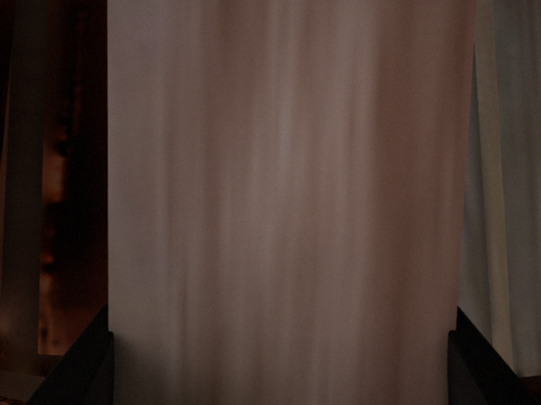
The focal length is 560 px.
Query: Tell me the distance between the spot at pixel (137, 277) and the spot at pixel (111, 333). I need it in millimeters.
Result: Roughly 13 millimeters
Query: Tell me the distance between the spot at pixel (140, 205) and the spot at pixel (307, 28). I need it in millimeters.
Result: Roughly 48 millimeters
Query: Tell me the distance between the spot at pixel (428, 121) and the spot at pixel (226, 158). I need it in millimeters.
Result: Roughly 41 millimeters
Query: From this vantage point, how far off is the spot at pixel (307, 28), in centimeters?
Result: Roughly 11.0 centimeters
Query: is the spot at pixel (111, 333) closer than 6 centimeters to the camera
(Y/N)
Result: N
